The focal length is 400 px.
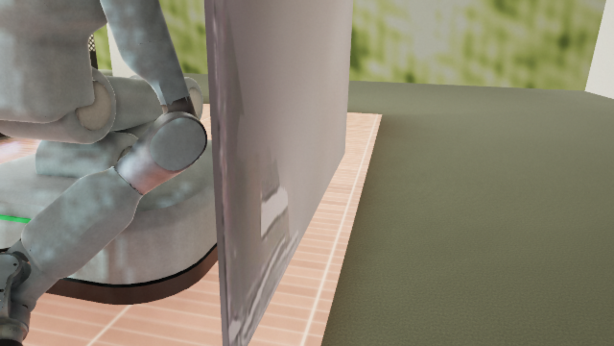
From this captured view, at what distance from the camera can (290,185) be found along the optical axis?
59.9cm

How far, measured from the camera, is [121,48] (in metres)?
0.648

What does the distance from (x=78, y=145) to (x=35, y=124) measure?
0.428 ft

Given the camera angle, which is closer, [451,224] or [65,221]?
[65,221]

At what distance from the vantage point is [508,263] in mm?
1117

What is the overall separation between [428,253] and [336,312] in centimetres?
39.5

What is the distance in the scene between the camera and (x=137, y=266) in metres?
0.796

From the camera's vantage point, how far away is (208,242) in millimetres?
931

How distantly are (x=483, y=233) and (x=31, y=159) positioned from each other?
4.287 feet

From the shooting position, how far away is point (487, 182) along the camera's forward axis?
176.7 centimetres

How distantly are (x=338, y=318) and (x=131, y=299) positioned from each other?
0.430 m

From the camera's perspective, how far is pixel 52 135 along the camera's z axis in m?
0.775

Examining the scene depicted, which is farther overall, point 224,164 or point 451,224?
point 451,224

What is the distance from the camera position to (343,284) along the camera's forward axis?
39.62 inches

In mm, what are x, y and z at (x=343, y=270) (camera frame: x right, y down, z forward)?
(98, 257, 1065)

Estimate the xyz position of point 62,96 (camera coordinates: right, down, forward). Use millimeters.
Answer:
(-433, -135, 715)

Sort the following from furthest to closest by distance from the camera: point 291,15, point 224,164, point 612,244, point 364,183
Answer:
1. point 364,183
2. point 612,244
3. point 291,15
4. point 224,164
